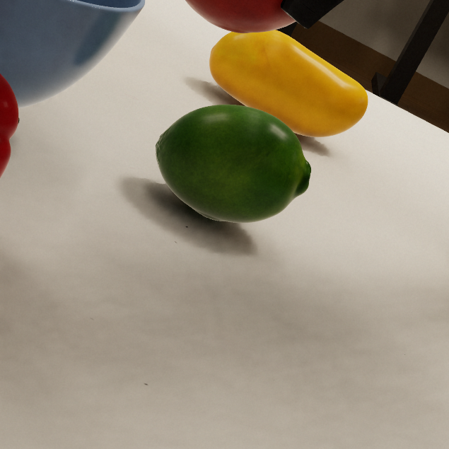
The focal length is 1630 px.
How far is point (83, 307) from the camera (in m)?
0.744
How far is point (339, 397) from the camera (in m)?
0.798
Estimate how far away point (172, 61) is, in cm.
122.8
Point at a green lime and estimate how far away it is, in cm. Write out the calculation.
Position in the image: (213, 161)
Opposite edges: (190, 111), (277, 214)
Size in the image = sqrt((277 - 190)^2 + (214 - 111)^2) = 135 px
True size ≈ 7.7 cm
Distance = focal length * true size / size in the image = 1630 * 7.7 / 135 = 93.0 cm
